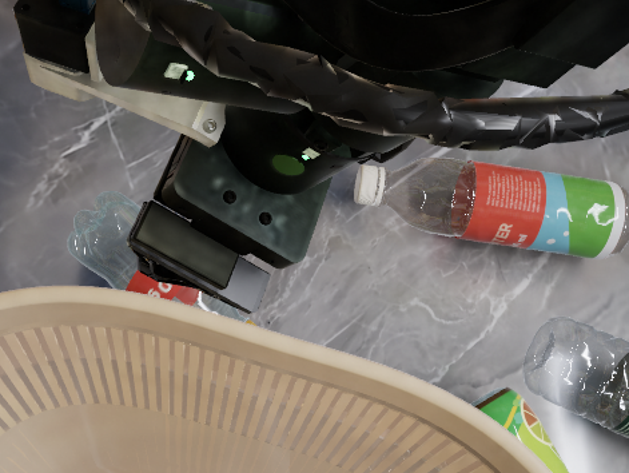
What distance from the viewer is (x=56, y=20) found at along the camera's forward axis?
28.7 cm

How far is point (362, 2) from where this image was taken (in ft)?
0.660

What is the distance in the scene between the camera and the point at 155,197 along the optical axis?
31.2cm

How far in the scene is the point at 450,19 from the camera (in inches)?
7.76

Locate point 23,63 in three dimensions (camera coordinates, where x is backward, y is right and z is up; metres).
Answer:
(-0.623, -0.242, 0.144)

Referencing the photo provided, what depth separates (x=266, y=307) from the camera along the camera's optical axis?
56.3 cm

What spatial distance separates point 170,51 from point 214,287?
14.4 centimetres

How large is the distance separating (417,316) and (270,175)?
299 millimetres

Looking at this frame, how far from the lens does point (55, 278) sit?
1.795 feet

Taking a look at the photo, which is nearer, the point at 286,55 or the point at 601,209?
the point at 286,55

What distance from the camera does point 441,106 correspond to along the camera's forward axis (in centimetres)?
14.7

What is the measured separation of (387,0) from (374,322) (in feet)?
1.274

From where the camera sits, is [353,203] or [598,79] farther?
[598,79]

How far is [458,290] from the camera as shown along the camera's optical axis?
59.4cm

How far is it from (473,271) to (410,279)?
0.170 feet

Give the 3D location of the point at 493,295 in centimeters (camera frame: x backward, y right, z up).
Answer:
(-59.7, 13.8, -4.6)

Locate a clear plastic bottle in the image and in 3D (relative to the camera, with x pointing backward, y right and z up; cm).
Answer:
(558, 360), at (-51.9, 16.3, -8.3)

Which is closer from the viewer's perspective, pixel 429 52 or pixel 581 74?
pixel 429 52
